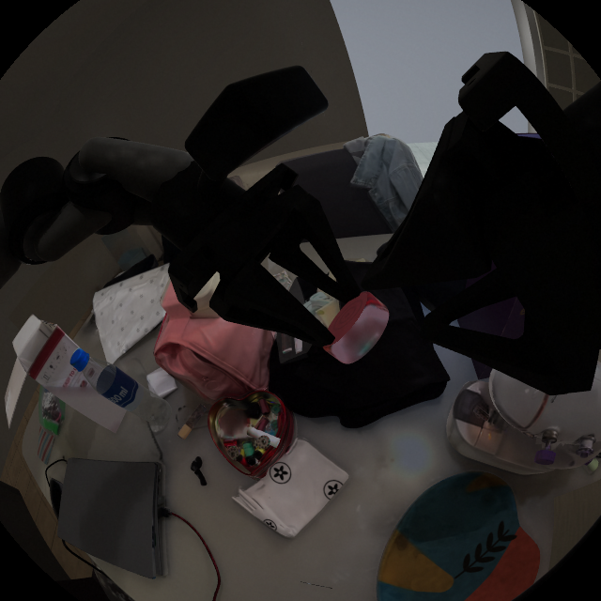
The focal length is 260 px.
distance the water bottle @ <100, 371> and the red heart tin @ <256, 396>
Answer: 9.6 inches
I'd like the distance from the camera to the white open carton @ <36, 339>.
Answer: 13.4 inches
Give me the range from the camera to the spot at pixel <477, 519>.
Answer: 6.8 inches
